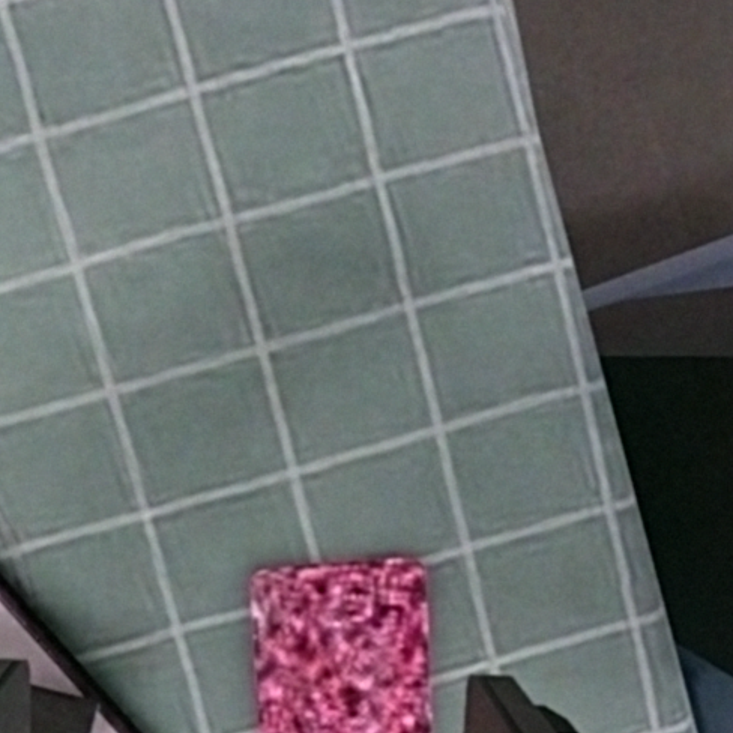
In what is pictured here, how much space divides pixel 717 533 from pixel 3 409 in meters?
0.27

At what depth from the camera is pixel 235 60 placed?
251mm

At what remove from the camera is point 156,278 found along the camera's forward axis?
0.25 metres

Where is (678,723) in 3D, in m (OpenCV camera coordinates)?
(0.102, 0.119, 0.282)

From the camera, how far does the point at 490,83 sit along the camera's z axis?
0.873 ft

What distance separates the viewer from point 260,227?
0.831 ft

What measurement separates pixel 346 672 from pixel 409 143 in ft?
0.54

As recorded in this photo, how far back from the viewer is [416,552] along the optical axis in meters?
0.26

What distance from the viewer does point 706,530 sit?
1.134ft

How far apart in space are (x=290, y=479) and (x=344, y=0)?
0.14 metres

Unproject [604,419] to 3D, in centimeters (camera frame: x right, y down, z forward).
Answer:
(7.5, 1.8, 27.6)

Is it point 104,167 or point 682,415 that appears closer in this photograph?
point 104,167

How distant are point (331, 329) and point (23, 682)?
0.15 metres

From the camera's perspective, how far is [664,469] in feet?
1.20

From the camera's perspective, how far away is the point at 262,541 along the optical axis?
25.5 cm

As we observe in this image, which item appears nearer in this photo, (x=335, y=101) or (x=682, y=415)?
(x=335, y=101)

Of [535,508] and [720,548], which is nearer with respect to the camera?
[535,508]

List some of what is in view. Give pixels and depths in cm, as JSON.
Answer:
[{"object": "pink rectangle", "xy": [358, 651], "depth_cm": 25.9}]
